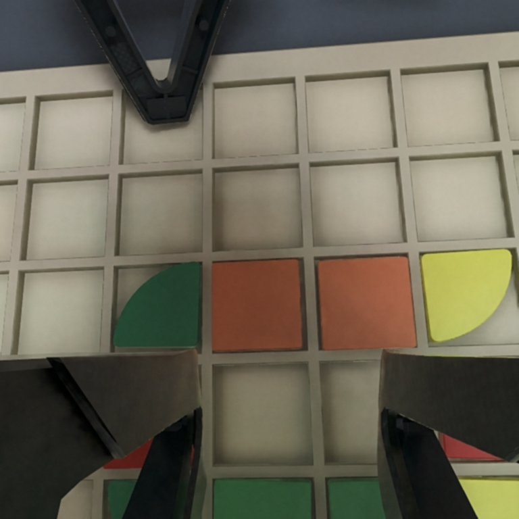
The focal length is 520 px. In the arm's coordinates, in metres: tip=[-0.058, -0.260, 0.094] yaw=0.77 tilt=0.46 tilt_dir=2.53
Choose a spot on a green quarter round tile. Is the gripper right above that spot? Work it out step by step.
Green quarter round tile: pixel (178, 311)
Where the gripper would land: (293, 387)
Gap right in the picture ≈ -0.033 m
Gap up in the picture ≈ 0.021 m
Picture right, in the arm's axes = (cos(yaw), sin(yaw)) = (cos(0.77), sin(0.77)) = (0.718, 0.696)
Picture up, in the arm's axes = (-sin(yaw), cos(yaw)) = (-0.696, 0.718)
Move = gap right · picture right + gap up · picture up = -0.033 · (0.718, 0.696) + 0.021 · (-0.696, 0.718) = (-0.038, -0.008) m
Target = tip + move = (-0.058, -0.260) + (-0.038, -0.008) = (-0.096, -0.268) m
Length of the move = √((-0.038)² + (-0.008)²) = 0.039 m
Lined up (within 0.02 m)? 0.039 ≥ 0.02, so no
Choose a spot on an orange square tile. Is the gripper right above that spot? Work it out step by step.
Orange square tile: pixel (349, 286)
Where the gripper would land: (293, 387)
Gap right in the picture ≈ 0.017 m
Gap up in the picture ≈ 0.027 m
Picture right, in the arm's axes = (cos(yaw), sin(yaw)) = (cos(0.77), sin(0.77)) = (0.718, 0.696)
Picture up, in the arm's axes = (-sin(yaw), cos(yaw)) = (-0.696, 0.718)
Move = gap right · picture right + gap up · picture up = 0.017 · (0.718, 0.696) + 0.027 · (-0.696, 0.718) = (-0.007, 0.031) m
Target = tip + move = (-0.058, -0.260) + (-0.007, 0.031) = (-0.065, -0.229) m
Length of the move = √((-0.007)² + 0.031²) = 0.032 m
Lined up (within 0.02 m)? 0.032 ≥ 0.02, so no
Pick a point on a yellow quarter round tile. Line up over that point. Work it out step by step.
Yellow quarter round tile: pixel (457, 292)
Where the gripper would land: (293, 387)
Gap right in the picture ≈ 0.045 m
Gap up in the picture ≈ 0.025 m
Picture right, in the arm's axes = (cos(yaw), sin(yaw)) = (cos(0.77), sin(0.77)) = (0.718, 0.696)
Picture up, in the arm's axes = (-sin(yaw), cos(yaw)) = (-0.696, 0.718)
Move = gap right · picture right + gap up · picture up = 0.045 · (0.718, 0.696) + 0.025 · (-0.696, 0.718) = (0.015, 0.049) m
Target = tip + move = (-0.058, -0.260) + (0.015, 0.049) = (-0.043, -0.211) m
Length of the move = √(0.015² + 0.049²) = 0.051 m
Already lined up (within 0.02 m)? 0.051 ≥ 0.02, so no
